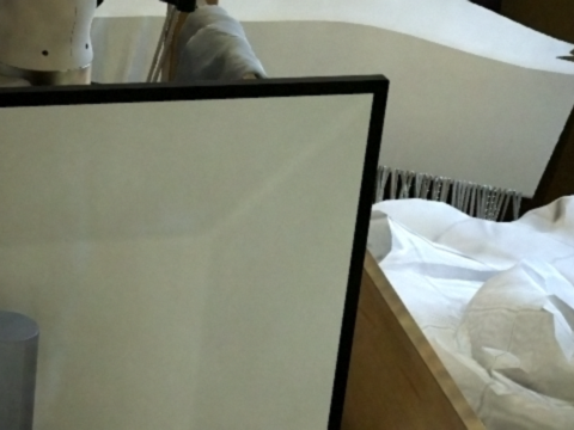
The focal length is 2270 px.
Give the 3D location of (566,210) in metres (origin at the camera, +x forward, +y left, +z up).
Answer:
(3.259, -0.400, 0.006)

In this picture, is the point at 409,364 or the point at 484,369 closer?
the point at 409,364

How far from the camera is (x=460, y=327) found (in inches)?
110.92

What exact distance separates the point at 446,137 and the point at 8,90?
2.134m

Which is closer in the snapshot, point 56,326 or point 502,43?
point 56,326

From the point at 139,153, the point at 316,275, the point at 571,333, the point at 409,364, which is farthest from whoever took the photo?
the point at 571,333

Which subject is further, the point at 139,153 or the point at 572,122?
the point at 572,122

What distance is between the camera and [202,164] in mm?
1587

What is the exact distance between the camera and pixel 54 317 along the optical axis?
1.574 meters

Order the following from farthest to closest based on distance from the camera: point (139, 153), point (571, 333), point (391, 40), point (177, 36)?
1. point (391, 40)
2. point (177, 36)
3. point (571, 333)
4. point (139, 153)

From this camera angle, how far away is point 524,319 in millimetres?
2732

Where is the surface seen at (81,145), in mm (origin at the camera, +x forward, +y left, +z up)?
(1552, 140, 48)

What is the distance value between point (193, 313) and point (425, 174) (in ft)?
6.705

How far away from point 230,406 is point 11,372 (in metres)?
0.258

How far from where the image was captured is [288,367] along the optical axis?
169.1cm

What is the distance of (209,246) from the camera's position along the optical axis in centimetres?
159.7

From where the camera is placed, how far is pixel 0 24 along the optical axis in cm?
190.9

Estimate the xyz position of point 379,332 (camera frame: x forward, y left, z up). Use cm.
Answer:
(220.9, -9.0, -11.4)

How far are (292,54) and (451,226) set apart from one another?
519 mm

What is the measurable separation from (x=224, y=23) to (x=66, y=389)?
1368 millimetres

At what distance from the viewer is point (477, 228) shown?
10.426ft

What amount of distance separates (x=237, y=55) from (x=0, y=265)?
129.6 centimetres

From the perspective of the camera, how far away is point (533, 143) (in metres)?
3.627
